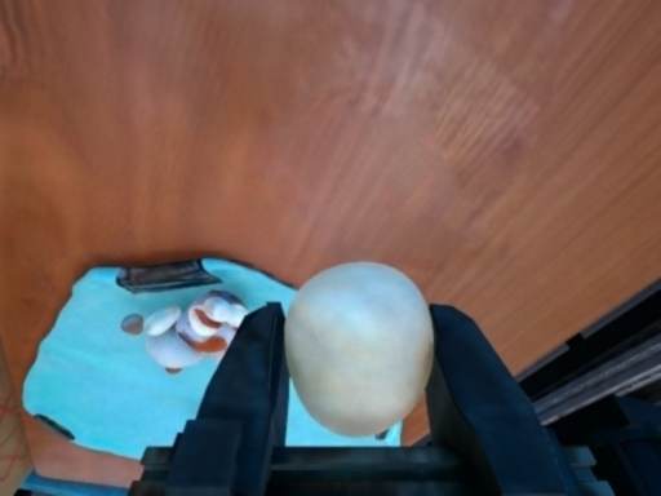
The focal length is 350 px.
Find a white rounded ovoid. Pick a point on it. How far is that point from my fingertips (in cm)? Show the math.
Where the fingertips would meet: at (355, 329), depth ≈ 11.0 cm
White rounded ovoid: at (371, 379), depth ≈ 8.3 cm
Ahead = object depth - fingertip depth = 8.3 - 11.0 = -2.7 cm
Right of the fingertips ≈ 0.2 cm
Down from the fingertips ≈ 0.6 cm
Distance = sqrt(ahead^2 + right^2 + down^2) = sqrt((-2.7)^2 + 0.2^2 + 0.6^2) = 2.8 cm
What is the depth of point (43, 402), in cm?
27.2
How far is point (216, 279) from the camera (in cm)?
18.4
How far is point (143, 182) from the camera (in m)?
0.152
